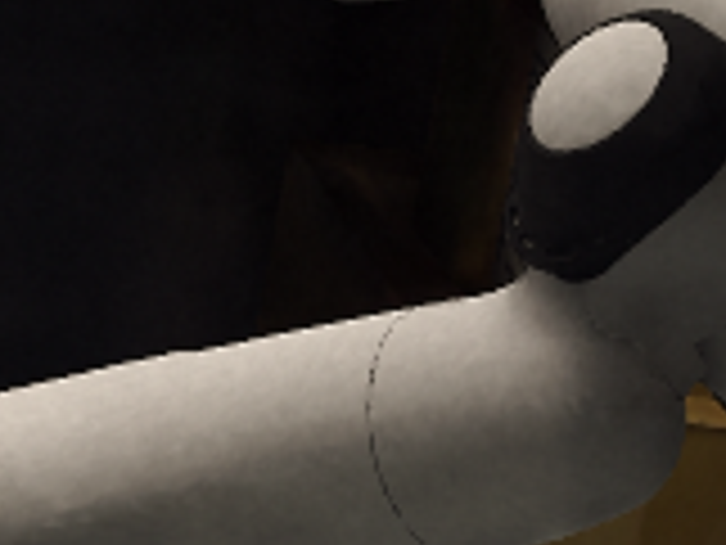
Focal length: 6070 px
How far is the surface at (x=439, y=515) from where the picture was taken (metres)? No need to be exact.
approximately 2.5 m
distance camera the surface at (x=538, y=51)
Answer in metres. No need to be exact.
approximately 3.7 m
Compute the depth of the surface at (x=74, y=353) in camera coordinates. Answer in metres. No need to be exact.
approximately 4.1 m
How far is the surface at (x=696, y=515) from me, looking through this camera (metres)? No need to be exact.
approximately 3.6 m
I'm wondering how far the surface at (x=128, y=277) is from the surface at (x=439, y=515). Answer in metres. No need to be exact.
approximately 1.6 m
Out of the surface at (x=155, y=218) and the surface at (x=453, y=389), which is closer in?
the surface at (x=453, y=389)
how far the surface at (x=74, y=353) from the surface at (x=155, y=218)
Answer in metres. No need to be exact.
approximately 0.1 m
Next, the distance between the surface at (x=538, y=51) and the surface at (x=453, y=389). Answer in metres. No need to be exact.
approximately 1.2 m
